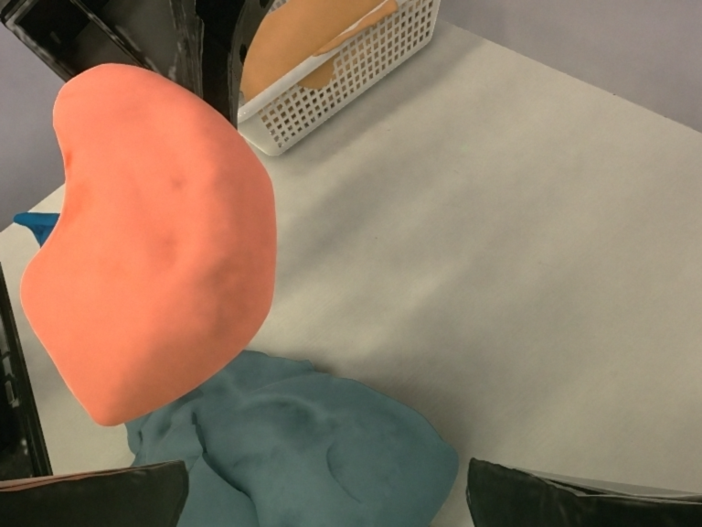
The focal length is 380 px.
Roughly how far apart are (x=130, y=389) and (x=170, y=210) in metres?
0.055

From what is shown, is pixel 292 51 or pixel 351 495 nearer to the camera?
pixel 351 495

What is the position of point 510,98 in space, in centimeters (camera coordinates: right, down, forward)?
(18.4, -19.1, 43.7)

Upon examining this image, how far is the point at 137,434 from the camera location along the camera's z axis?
0.333m

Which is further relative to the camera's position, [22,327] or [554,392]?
[22,327]

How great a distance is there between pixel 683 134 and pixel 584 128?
8.4 cm

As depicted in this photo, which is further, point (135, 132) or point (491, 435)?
point (491, 435)

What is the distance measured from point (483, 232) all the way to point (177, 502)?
0.340 m

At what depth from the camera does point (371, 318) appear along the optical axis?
367 mm

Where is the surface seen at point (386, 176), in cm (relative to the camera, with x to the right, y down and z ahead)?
(4.1, -10.1, 43.6)

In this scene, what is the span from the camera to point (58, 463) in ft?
1.275

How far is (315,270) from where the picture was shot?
406 mm

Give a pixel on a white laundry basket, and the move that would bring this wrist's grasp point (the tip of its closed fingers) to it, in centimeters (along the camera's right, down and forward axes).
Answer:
(252, 128), offset (-10.3, -20.2, 31.9)

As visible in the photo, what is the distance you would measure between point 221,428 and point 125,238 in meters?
0.197

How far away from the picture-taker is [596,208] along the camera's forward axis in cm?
35.5

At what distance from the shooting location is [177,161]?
12.5 cm

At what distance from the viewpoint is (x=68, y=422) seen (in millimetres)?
406

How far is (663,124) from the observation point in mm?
373
